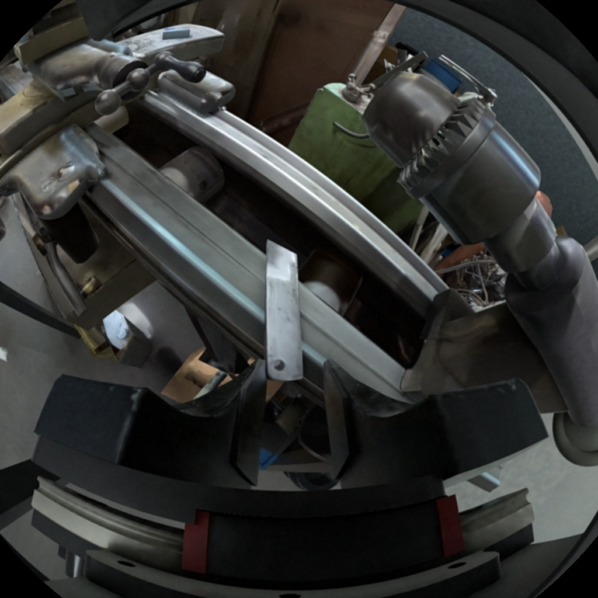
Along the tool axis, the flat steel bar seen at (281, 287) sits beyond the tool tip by 4.4 centimetres.
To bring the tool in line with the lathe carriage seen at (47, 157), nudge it left.
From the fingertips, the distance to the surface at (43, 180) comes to 21.9 centimetres.
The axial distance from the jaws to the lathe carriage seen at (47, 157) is 8.1 centimetres.
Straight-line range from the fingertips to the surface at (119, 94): 17.9 centimetres.
